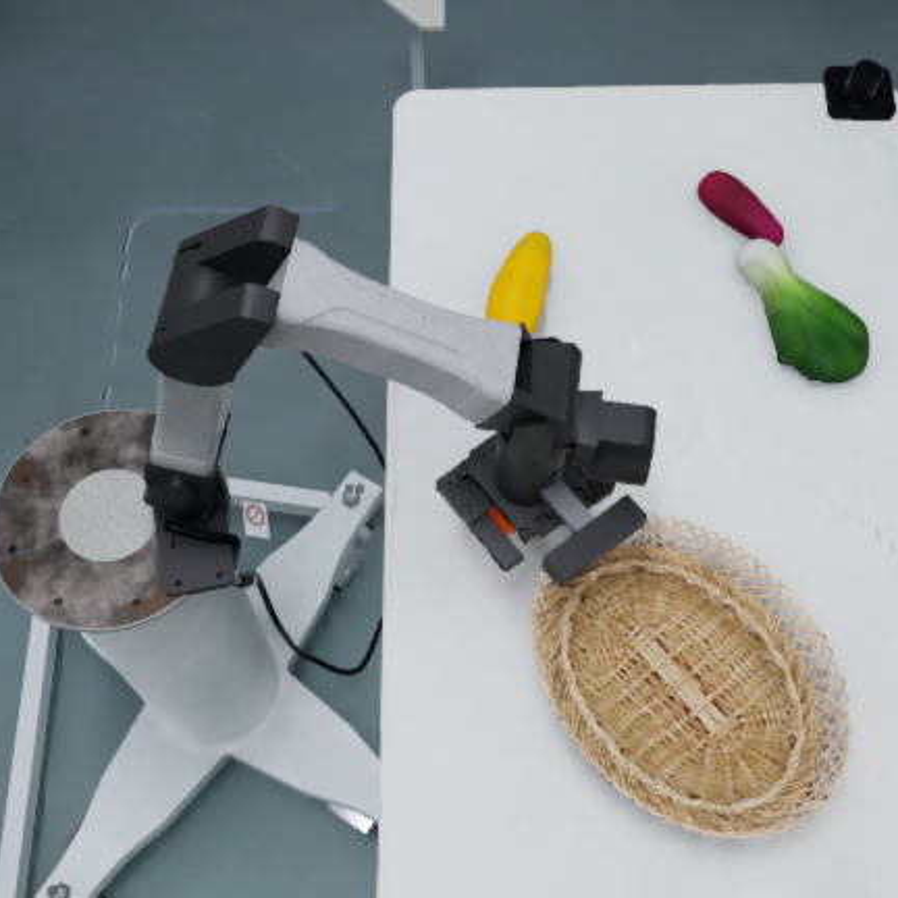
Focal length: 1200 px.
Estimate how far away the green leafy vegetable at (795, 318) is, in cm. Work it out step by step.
Physical span: about 17.3 cm
Opposite edges: (735, 267), (860, 374)
Apparent span = sqrt((860 - 735)^2 + (374 - 267)^2) = 165 px
Distance from the camera = focal length * physical span / apparent span = 1200 * 17.3 / 165 = 125.8 cm
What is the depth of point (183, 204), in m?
2.291
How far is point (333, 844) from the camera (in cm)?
177.0
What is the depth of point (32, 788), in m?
1.743
